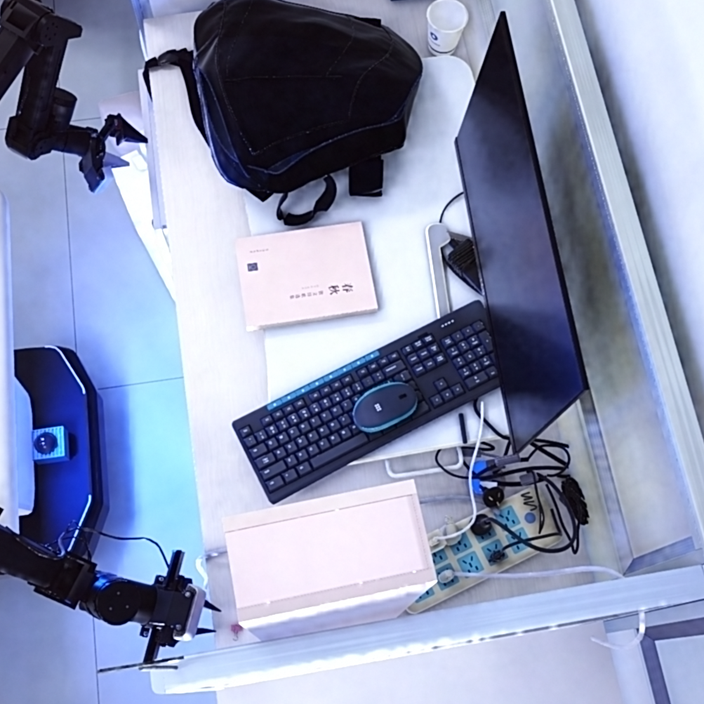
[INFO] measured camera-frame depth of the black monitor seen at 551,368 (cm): 118
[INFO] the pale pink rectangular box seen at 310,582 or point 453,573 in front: pale pink rectangular box seen at 310,582
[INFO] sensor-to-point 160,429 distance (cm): 229
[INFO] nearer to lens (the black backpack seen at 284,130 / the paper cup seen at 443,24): black backpack
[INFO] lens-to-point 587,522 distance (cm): 145
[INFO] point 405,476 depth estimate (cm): 147
